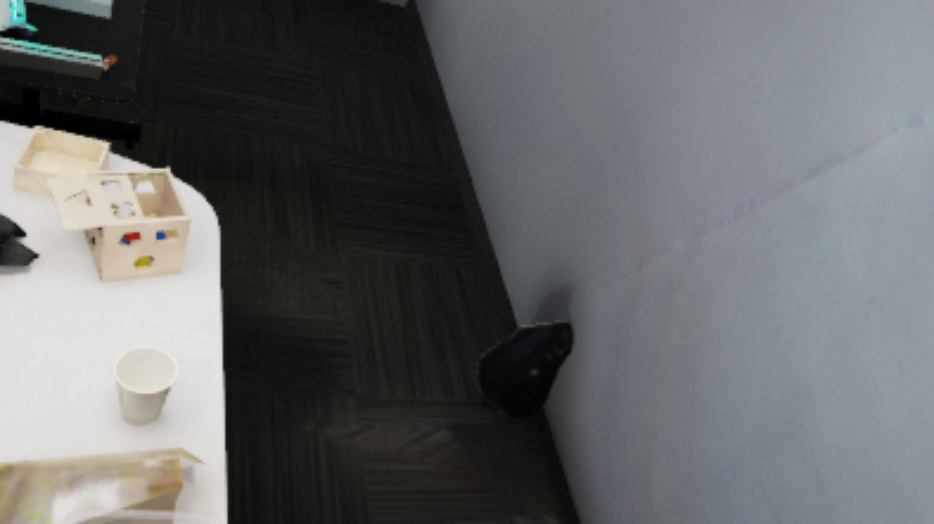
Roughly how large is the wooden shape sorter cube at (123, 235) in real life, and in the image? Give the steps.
Physical size ≈ 19.4 cm
Opposite edges: (116, 171), (128, 279)
Apparent size = sqrt((128 - 116)^2 + (279 - 171)^2) = 109 px
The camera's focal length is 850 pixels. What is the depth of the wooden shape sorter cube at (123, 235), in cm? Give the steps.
Depth = focal length * physical size / apparent size = 850 * 19.4 / 109 = 151.3 cm
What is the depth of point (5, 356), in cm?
134.5
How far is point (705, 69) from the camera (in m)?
2.055
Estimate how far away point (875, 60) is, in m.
1.584
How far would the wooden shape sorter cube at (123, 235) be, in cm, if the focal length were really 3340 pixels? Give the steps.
Depth = focal length * physical size / apparent size = 3340 * 19.4 / 109 = 594.5 cm
